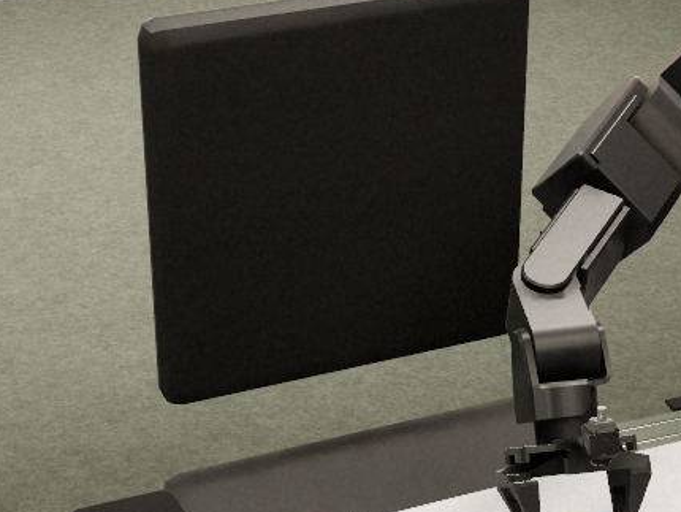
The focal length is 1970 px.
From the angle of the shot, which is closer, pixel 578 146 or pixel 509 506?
pixel 509 506

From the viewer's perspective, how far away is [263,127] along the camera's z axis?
2079 millimetres

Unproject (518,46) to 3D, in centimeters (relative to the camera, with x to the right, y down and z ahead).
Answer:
(19.5, -22.8, 215.9)

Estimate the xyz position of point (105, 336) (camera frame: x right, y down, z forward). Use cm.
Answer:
(-39.6, 13.6, 334.2)

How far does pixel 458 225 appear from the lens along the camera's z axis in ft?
7.31

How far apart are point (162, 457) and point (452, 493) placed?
96.3cm

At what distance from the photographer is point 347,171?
2.14m

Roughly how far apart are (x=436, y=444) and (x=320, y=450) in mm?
131

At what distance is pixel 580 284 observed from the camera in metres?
1.73

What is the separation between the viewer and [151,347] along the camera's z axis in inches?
130.22

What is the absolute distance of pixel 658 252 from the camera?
3607 mm

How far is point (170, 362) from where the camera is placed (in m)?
2.16

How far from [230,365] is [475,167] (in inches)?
13.82

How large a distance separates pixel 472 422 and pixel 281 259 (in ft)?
1.00

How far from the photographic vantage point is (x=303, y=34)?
2.05 meters

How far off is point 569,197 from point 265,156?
0.42m

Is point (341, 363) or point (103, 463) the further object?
point (103, 463)

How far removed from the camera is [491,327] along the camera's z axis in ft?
7.58

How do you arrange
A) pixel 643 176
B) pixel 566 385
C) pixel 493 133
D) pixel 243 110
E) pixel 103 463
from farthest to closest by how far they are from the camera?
pixel 103 463, pixel 493 133, pixel 243 110, pixel 643 176, pixel 566 385

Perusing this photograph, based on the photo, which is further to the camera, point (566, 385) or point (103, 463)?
point (103, 463)

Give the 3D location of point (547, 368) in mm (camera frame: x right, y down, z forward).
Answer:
(174, 94, 1652)

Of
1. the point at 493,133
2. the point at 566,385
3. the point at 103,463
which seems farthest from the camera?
the point at 103,463

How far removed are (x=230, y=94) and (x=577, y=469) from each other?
620mm
